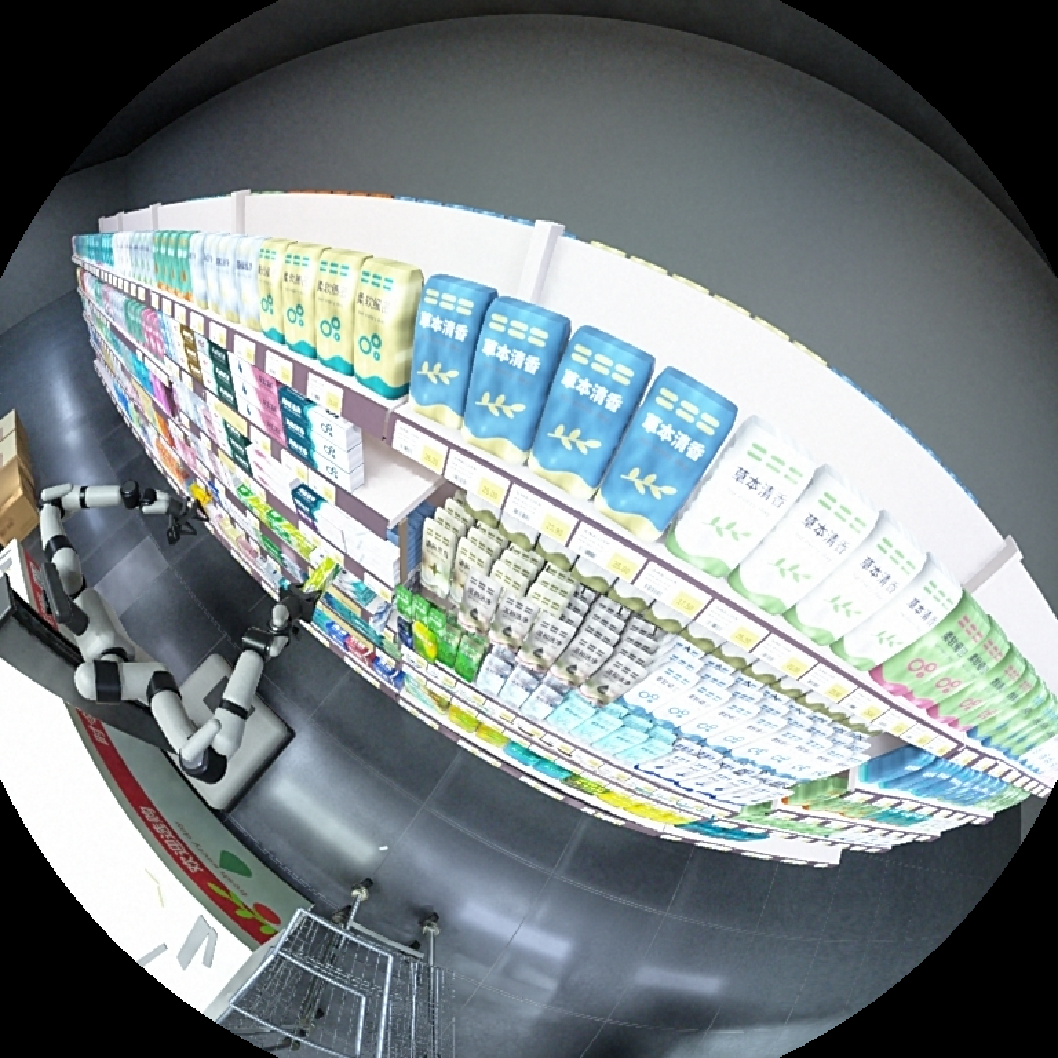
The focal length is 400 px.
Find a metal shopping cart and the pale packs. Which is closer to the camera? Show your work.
Metal shopping cart: at (335, 936), depth: about 75.2 cm
Pale packs: at (525, 686), depth: about 88.6 cm
Compare the depths: 75.2 < 88.6
Closer to the camera: metal shopping cart
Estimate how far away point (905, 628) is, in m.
0.34
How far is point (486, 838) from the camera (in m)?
1.24
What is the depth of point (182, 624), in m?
1.40
